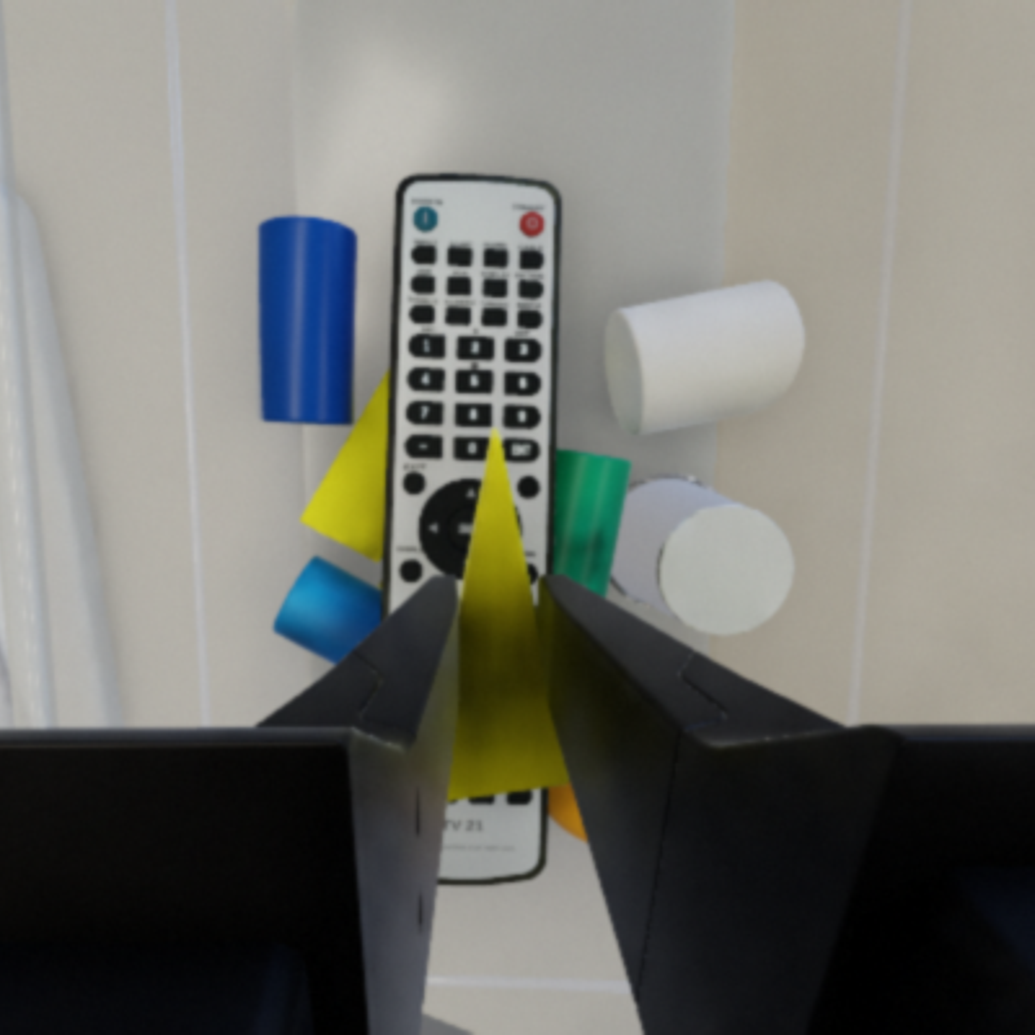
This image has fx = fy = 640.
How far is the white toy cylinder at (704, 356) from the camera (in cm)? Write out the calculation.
True span ≈ 3.7 cm
Opposite edges: (693, 295), (717, 419)
Span in the image = √((717 − 693)² + (419 − 295)²) = 126 px
Depth = focal length × true span / span in the image = 640 × 3.7 / 126 = 18.8 cm
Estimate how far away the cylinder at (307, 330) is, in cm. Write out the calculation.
True span ≈ 5.9 cm
Opposite edges: (307, 217), (307, 423)
Span in the image = 423 − 217 = 206 px
Depth = focal length × true span / span in the image = 640 × 5.9 / 206 = 18.3 cm
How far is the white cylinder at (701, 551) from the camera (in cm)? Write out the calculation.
True span ≈ 3.6 cm
Opposite edges: (672, 617), (726, 498)
Span in the image = √((726 − 672)² + (617 − 498)²) = 131 px
Depth = focal length × true span / span in the image = 640 × 3.6 / 131 = 17.6 cm
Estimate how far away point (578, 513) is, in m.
0.195
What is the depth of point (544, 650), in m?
0.100
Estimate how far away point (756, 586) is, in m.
0.174
